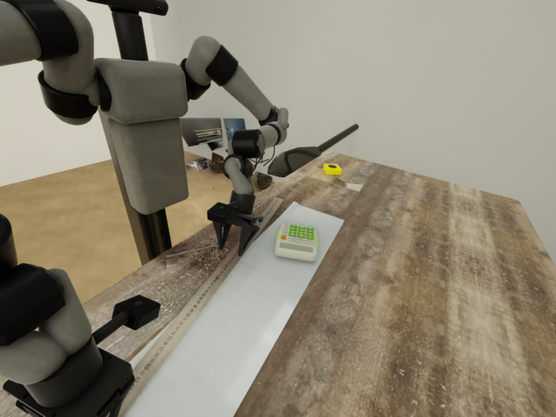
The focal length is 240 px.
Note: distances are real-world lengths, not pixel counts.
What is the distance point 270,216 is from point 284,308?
330 millimetres

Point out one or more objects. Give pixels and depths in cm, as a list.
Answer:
- light grey sheet [240,307]: 49.4 cm
- steel ruler [164,349]: 41.0 cm

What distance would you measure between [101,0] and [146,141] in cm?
29.1

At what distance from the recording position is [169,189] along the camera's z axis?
76.9cm

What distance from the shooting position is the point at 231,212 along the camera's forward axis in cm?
47.9

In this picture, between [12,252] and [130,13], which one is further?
[130,13]

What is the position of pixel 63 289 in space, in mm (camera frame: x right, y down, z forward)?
(-209, 79, 238)

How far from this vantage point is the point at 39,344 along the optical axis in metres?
0.215

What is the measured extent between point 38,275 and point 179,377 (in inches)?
10.42

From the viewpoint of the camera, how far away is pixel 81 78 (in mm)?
499

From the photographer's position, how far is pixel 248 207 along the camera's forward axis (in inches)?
21.65

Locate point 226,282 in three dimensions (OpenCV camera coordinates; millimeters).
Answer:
(-116, 164, 544)

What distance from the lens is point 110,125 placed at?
2.081 ft

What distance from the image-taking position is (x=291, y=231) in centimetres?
69.6

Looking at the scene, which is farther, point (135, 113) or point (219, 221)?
point (135, 113)

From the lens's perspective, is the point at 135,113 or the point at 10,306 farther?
the point at 135,113

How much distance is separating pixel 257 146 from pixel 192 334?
39.1cm

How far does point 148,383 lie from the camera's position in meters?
0.369
